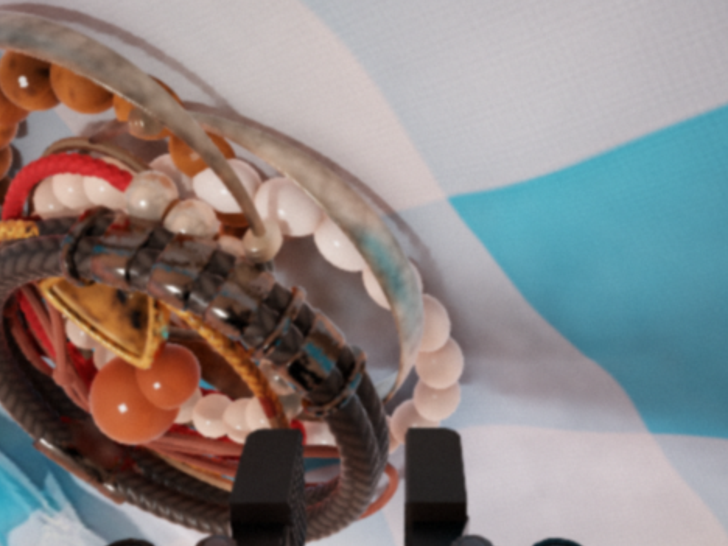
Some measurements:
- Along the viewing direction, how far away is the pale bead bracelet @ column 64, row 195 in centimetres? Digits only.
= 14
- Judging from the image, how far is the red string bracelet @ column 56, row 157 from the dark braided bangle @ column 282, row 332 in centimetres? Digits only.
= 4
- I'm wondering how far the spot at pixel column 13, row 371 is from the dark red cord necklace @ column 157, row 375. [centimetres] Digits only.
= 4
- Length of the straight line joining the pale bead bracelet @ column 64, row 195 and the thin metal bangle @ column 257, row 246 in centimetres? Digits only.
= 3
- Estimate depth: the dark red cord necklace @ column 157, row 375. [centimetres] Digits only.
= 15
